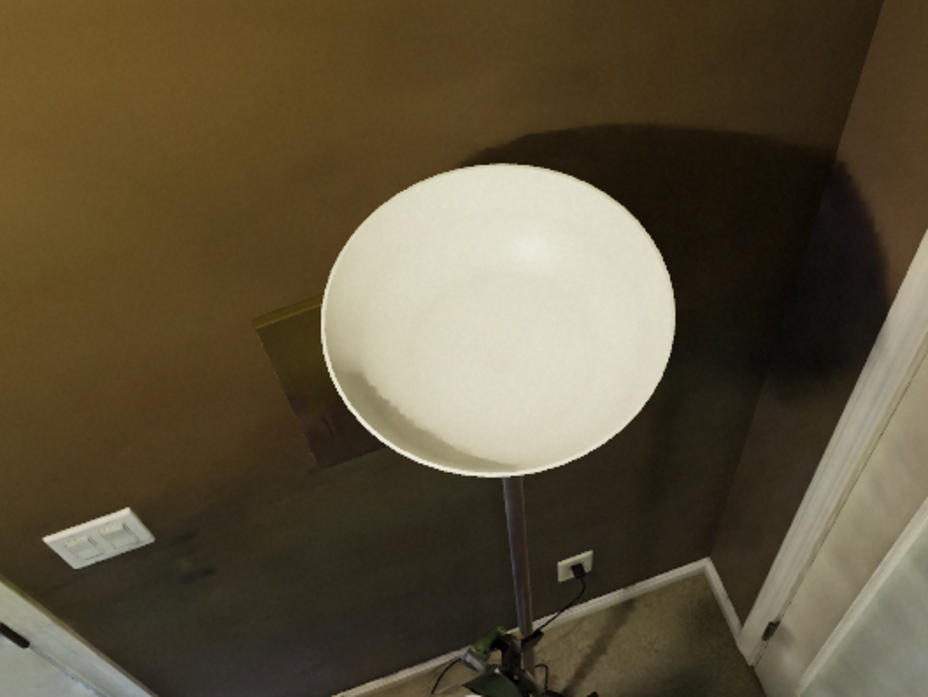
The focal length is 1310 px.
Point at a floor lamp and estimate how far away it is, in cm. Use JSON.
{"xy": [521, 334], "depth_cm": 113.4}
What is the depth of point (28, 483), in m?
1.504
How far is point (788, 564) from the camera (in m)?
2.208
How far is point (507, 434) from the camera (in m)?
1.089
